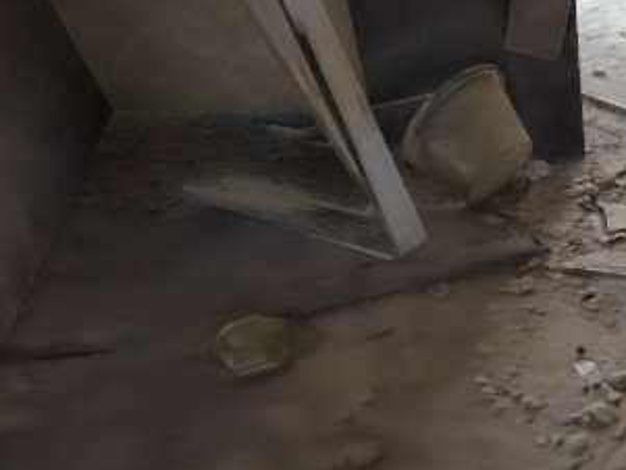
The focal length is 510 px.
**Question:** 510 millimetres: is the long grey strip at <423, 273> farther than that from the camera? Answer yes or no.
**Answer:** Yes.

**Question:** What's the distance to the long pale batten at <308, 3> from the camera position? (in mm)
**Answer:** Somewhere near 799 millimetres.

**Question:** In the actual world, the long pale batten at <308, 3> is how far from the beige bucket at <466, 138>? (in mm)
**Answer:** That's roughly 323 millimetres.

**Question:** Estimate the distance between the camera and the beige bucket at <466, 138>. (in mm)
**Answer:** Close to 864 millimetres.

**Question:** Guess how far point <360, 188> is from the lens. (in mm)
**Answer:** 1011 millimetres.

